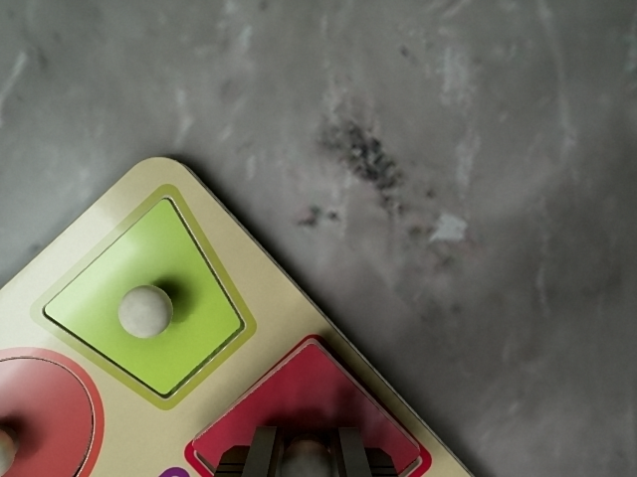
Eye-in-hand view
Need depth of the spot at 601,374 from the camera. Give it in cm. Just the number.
16.5
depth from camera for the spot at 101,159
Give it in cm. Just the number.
16.0
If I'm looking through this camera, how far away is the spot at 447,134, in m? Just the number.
0.161
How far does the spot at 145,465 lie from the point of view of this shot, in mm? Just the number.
157
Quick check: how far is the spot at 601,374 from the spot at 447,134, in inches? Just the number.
3.1
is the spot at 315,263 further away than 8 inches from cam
No.
